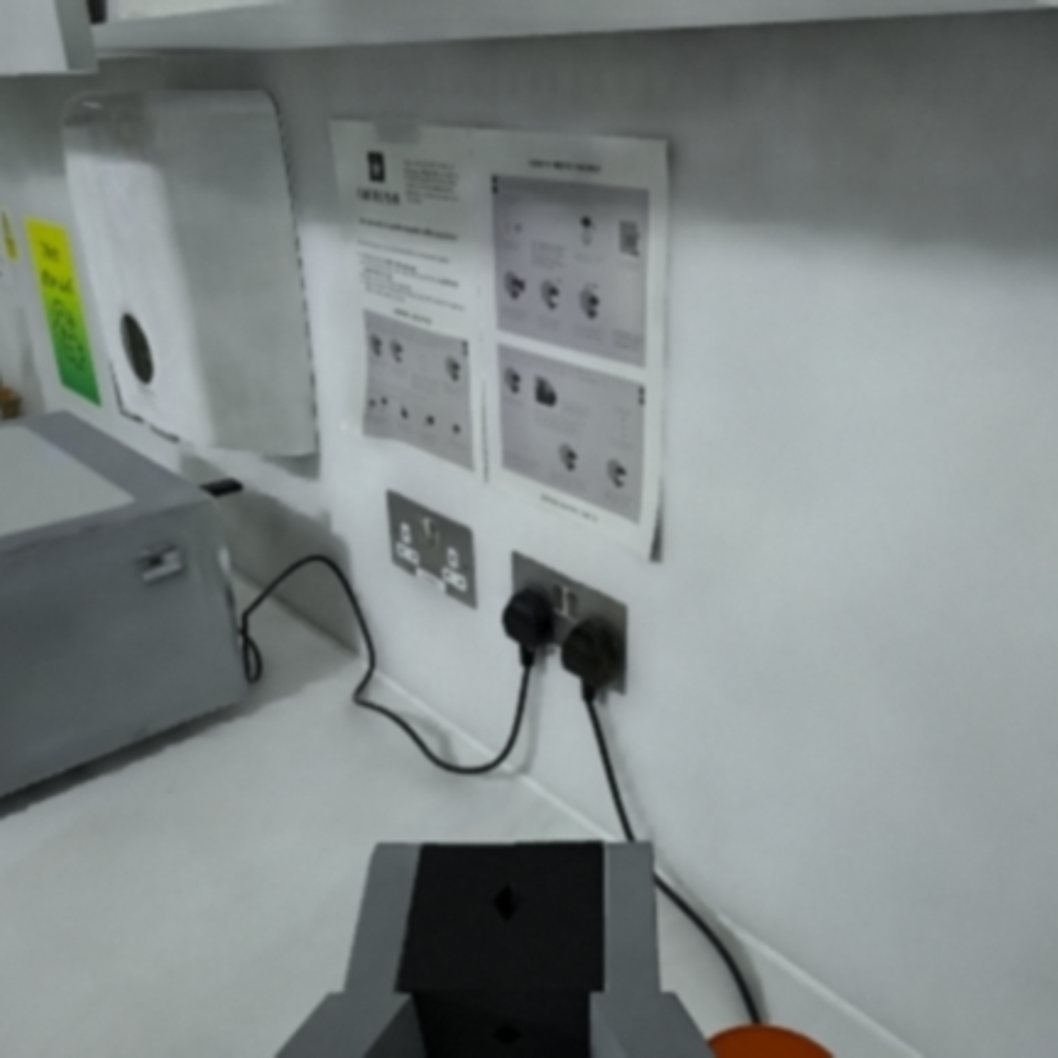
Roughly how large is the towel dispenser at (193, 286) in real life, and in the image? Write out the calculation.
Actual size ≈ 34.0 cm
Edges: (167, 90), (215, 447)
Size in pixels = √((215 − 167)² + (447 − 90)²) = 360 px
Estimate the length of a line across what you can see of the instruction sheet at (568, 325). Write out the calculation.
Actual size ≈ 29.5 cm
Edges: (568, 135), (568, 521)
Size in pixels = 521 − 135 = 386 px
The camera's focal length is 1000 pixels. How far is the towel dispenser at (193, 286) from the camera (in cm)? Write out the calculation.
Distance from the camera = focal length × actual size / size in pixels = 1000 × 34.0 / 360 = 94.4 cm
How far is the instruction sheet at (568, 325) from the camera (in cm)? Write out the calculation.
Distance from the camera = focal length × actual size / size in pixels = 1000 × 29.5 / 386 = 76.4 cm
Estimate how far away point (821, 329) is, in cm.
59.8
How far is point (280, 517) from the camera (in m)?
1.250
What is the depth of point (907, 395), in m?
0.569
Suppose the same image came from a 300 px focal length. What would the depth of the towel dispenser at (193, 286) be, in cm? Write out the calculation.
Distance from the camera = focal length × actual size / size in pixels = 300 × 34.0 / 360 = 28.3 cm
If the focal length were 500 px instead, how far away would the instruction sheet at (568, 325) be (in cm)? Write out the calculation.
Distance from the camera = focal length × actual size / size in pixels = 500 × 29.5 / 386 = 38.2 cm
